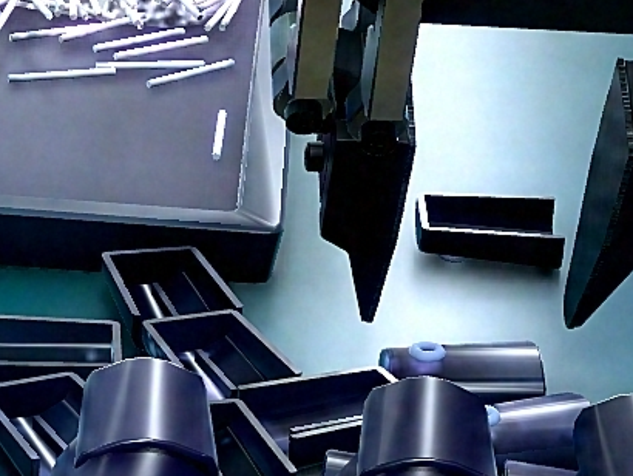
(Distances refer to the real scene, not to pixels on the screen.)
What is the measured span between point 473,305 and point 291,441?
0.287ft

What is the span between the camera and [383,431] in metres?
0.477

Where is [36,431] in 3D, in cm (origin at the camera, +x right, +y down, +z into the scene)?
(-4.8, 3.3, 55.6)

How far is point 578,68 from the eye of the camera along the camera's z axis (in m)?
0.748

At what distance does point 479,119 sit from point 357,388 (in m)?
0.154

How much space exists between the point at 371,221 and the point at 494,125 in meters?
0.170

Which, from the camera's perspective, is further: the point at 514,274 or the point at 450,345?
the point at 514,274

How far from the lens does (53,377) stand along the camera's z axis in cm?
56.1

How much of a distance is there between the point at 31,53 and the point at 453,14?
0.238 m

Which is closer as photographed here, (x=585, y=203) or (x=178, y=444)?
(x=178, y=444)

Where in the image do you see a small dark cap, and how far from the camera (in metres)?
(497, 231), 0.649 metres

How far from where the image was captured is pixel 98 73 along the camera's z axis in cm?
71.4

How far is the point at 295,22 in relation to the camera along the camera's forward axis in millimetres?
523

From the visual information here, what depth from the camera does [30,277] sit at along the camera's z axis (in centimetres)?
62.2

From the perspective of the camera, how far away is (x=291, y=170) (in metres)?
0.680

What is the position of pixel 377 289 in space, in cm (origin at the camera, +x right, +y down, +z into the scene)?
(1.1, 0.9, 56.7)

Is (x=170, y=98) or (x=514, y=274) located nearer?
(x=514, y=274)

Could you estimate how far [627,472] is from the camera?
470 mm
